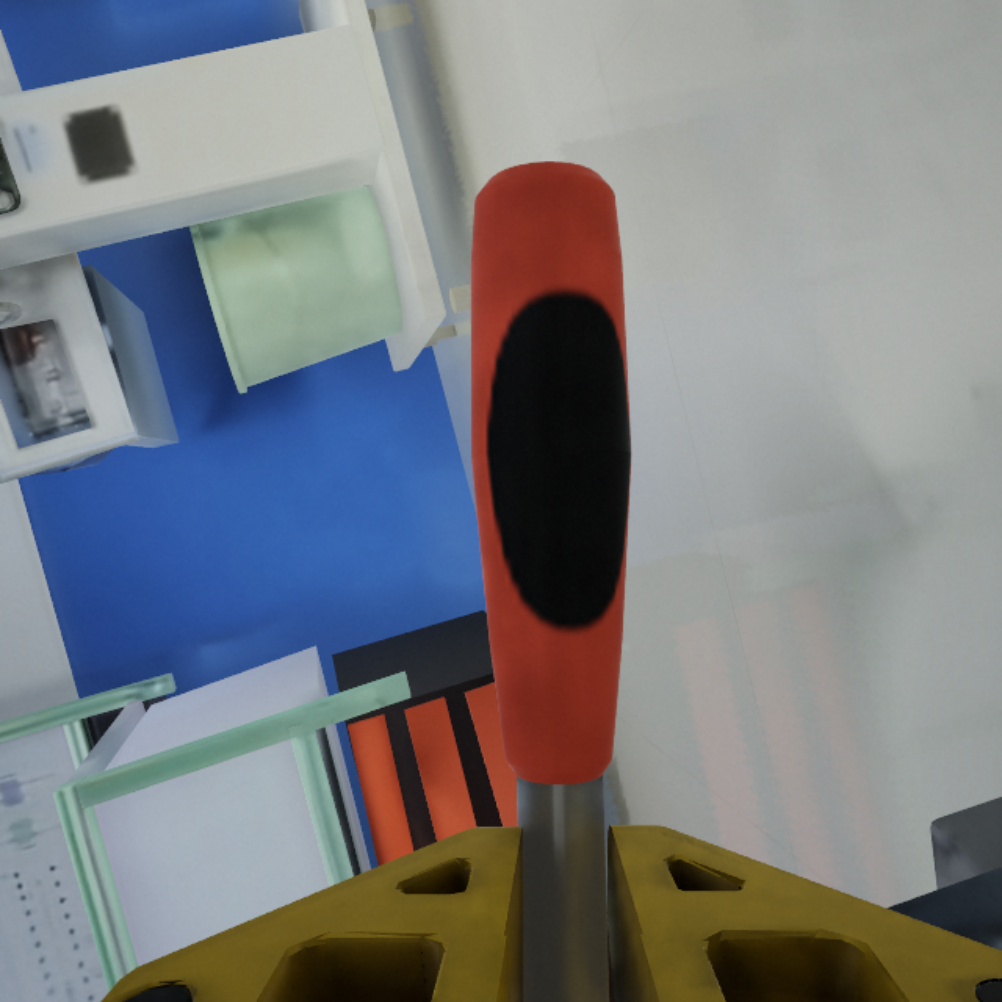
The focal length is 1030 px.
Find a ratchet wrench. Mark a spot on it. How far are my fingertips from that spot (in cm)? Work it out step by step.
Where the fingertips would meet: at (566, 872), depth: about 9.6 cm
Ratchet wrench: at (520, 378), depth: about 8.9 cm
Ahead = object depth - fingertip depth = 8.9 - 9.6 = -0.7 cm
Right of the fingertips: about -0.4 cm
Down from the fingertips: about -4.5 cm
Distance = sqrt(ahead^2 + right^2 + down^2) = sqrt((-0.7)^2 + (-0.4)^2 + (-4.5)^2) = 4.6 cm
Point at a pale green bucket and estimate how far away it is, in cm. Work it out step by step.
Pixel: (338, 293)
Opposite edges: (213, 310), (391, 259)
Size in the image = sqrt((391 - 213)^2 + (310 - 259)^2) = 185 px
Actual size: about 30.9 cm
Depth = focal length * actual size / size in the image = 1030 * 30.9 / 185 = 172.0 cm
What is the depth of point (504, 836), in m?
0.089
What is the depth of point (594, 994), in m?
0.091
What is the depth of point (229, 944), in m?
0.072
